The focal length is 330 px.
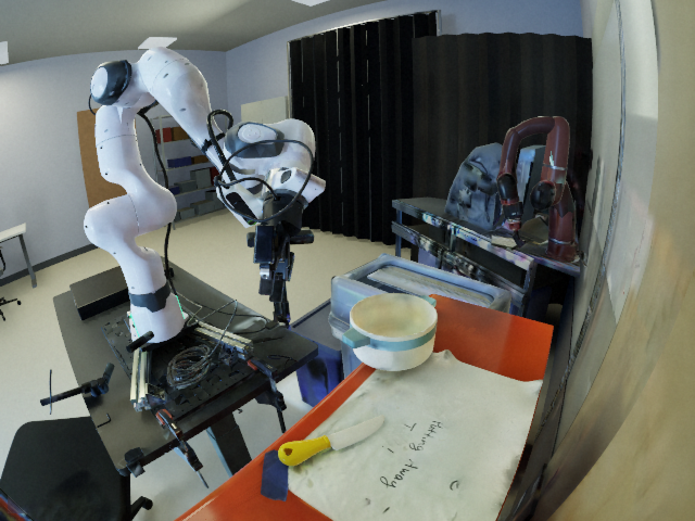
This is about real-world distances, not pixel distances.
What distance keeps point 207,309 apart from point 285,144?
0.717m

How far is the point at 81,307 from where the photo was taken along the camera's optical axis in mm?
960

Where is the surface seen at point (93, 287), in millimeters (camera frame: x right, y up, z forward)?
(-1062, -111, 1114)

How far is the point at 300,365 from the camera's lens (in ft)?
2.713

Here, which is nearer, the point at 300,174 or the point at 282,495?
the point at 282,495

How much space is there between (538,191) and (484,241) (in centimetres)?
55.0

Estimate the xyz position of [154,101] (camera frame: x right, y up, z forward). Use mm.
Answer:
(-484, 399, 674)

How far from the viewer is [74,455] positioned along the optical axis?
60.9 cm

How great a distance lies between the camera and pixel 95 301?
100.3 cm

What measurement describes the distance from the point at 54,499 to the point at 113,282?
0.898m

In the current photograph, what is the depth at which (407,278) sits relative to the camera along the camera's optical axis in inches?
43.09

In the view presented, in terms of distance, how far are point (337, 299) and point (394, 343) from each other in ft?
2.146

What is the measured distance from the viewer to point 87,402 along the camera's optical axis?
613mm

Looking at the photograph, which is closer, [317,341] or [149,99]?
[149,99]

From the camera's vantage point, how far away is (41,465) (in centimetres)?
53.5

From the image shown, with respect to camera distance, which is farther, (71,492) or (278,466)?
(71,492)

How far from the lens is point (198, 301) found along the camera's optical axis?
1126mm
